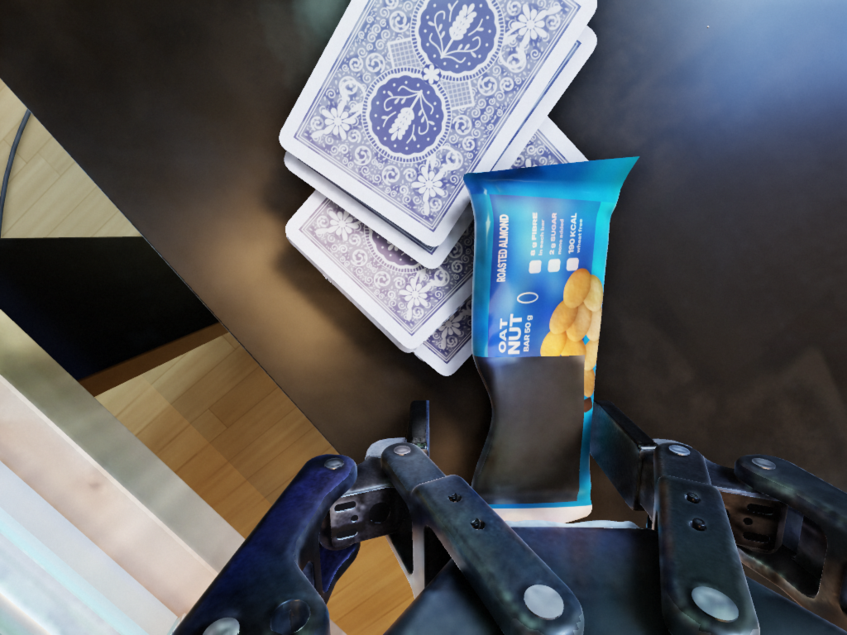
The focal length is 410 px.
Getting the TCP in line with the point at x=180, y=300 takes 25.8 centimeters to the left and 1.5 centimeters up.
Distance from the claw tips to the point at x=143, y=534 is estimated at 19.4 centimeters.
Seen from the gripper's frame, the fingertips reach the point at x=146, y=506 by moving 17.3 centimeters to the left, 6.2 centimeters down and 2.5 centimeters forward.
Ignoring sideways offset, the point at x=180, y=300 is ahead of the fingertips along the tool axis by 20.5 centimeters.
